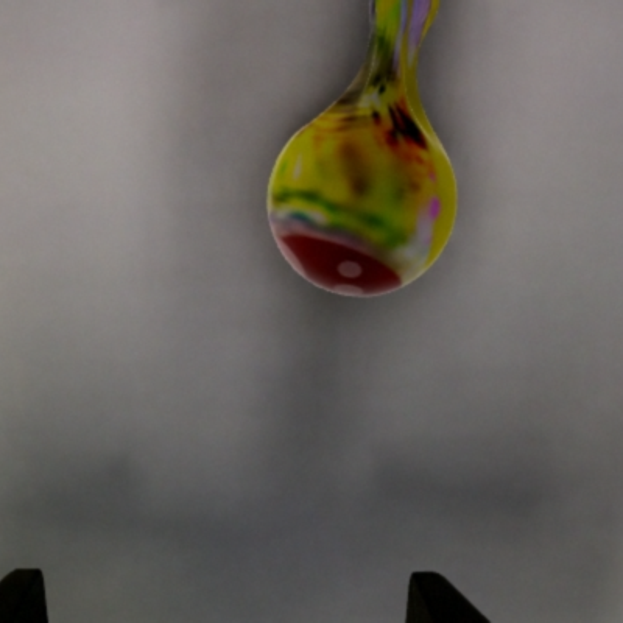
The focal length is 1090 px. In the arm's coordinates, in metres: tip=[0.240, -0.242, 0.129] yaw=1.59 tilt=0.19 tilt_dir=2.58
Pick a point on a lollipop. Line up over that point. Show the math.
Lollipop: pixel (351, 167)
Going straight down, the gripper lands at: (191, 397)
Error right in the image ≈ 0.019 m
Error up in the image ≈ 0.041 m
Image right, in the arm's axes = (cos(yaw), sin(yaw)) = (cos(1.59), sin(1.59)) = (-0.019, 1.000)
Image up, in the arm's axes = (-sin(yaw), cos(yaw)) = (-1.000, -0.019)
Move = error right × image right + error up × image up = 0.019 × (-0.019, 1.000) + 0.041 × (-1.000, -0.019) = (-0.041, 0.018) m
Goal = tip + move = (0.240, -0.242) + (-0.041, 0.018) = (0.199, -0.224) m
Distance to move = √((-0.041)² + 0.018²) = 0.045 m
Lined up before the move (within 0.02 m)? 0.045 ≥ 0.02, so no
